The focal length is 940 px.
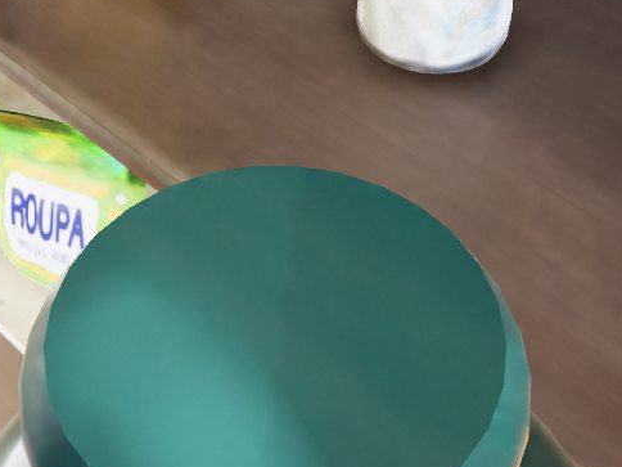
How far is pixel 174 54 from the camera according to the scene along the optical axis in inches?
14.23

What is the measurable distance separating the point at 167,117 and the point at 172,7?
0.067 metres

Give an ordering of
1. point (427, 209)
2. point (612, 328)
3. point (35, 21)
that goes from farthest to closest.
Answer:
point (35, 21), point (427, 209), point (612, 328)

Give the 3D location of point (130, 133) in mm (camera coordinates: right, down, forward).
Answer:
(-64, -35, 332)

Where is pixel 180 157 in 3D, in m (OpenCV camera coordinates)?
(-0.045, -0.026, 0.324)

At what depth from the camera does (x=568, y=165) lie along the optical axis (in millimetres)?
325

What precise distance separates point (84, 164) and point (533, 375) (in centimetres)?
41.5

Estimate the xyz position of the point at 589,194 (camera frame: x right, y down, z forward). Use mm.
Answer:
(93, -13, 315)

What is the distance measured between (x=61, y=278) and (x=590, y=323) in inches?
9.73

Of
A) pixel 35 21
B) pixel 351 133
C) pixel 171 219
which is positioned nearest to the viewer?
pixel 171 219

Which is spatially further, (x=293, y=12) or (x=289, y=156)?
(x=293, y=12)

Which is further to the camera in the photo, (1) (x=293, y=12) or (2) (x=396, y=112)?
(1) (x=293, y=12)

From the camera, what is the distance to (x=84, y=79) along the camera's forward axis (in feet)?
1.151

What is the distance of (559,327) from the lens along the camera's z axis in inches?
10.98

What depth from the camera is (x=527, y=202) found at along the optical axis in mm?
312

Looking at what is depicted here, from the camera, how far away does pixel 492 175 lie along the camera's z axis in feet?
1.052

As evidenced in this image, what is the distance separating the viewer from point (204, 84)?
1.148 ft

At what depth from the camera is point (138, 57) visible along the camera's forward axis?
360mm

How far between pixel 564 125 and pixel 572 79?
0.027 meters

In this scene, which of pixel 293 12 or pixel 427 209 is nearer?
pixel 427 209

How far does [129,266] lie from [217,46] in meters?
0.321

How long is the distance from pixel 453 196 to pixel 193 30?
13.0cm

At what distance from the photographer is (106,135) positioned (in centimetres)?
33.4
